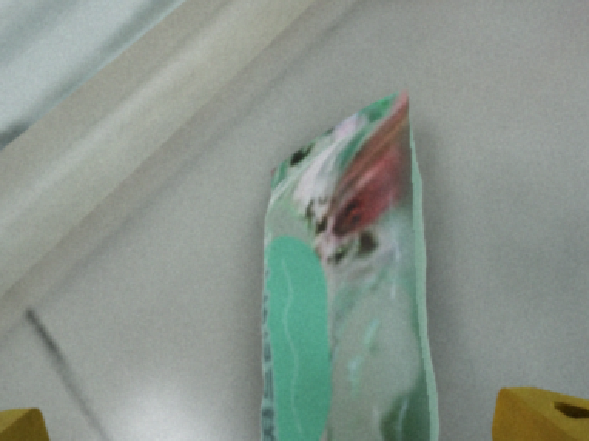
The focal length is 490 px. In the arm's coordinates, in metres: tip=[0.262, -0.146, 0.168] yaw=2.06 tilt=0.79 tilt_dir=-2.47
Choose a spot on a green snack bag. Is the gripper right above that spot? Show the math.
Green snack bag: pixel (358, 432)
Where the gripper would land: (316, 409)
Gap right in the image: about 0.014 m
Gap up in the image: about -0.006 m
Image right, in the arm's axes = (cos(yaw), sin(yaw)) = (cos(2.06), sin(2.06)) = (-0.470, 0.883)
Image up, in the arm's axes = (-sin(yaw), cos(yaw)) = (-0.883, -0.470)
Move = gap right * image right + gap up * image up = 0.014 * (-0.470, 0.883) + (-0.006) * (-0.883, -0.470) = (-0.001, 0.015) m
Goal = tip + move = (0.262, -0.146) + (-0.001, 0.015) = (0.261, -0.131) m
Length of the move = sqrt((-0.001)^2 + 0.015^2) = 0.015 m
Lined up (within 0.02 m)? 0.015 < 0.02, so yes
